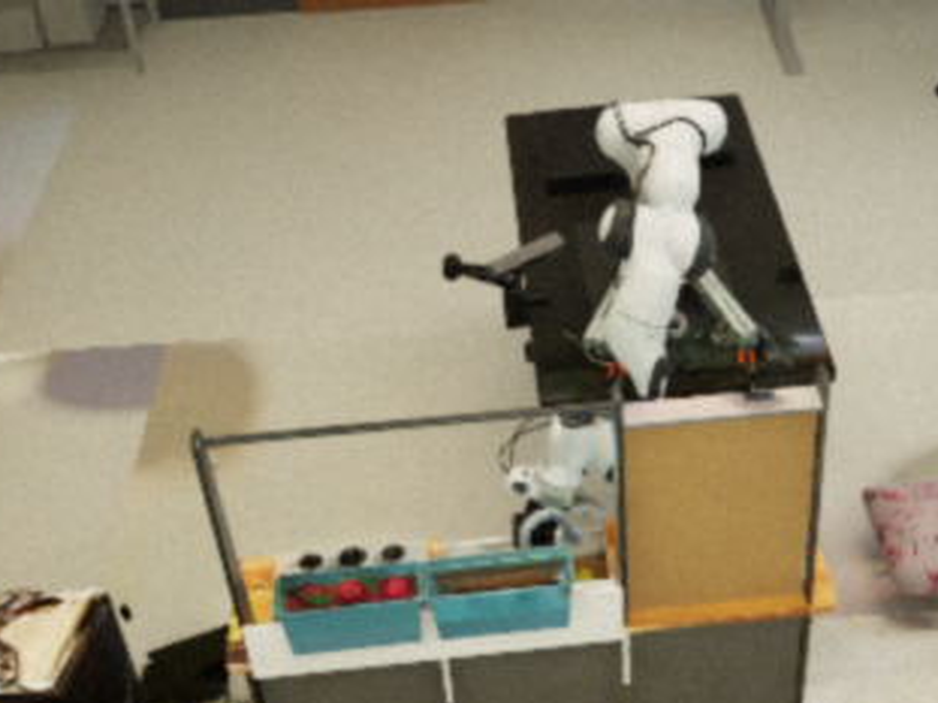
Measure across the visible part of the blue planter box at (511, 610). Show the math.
True span ≈ 23.8 cm
Opposite edges: (434, 619), (569, 605)
Apparent span = √((569 - 434)² + (619 - 605)²) = 136 px
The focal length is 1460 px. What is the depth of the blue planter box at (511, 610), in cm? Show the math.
Distance = focal length × true span / apparent span = 1460 × 23.8 / 136 = 255.5 cm
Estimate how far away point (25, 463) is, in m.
4.04
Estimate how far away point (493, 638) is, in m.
2.66
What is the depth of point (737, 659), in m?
2.76
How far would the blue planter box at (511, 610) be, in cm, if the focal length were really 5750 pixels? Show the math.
Distance = focal length × true span / apparent span = 5750 × 23.8 / 136 = 1006.2 cm
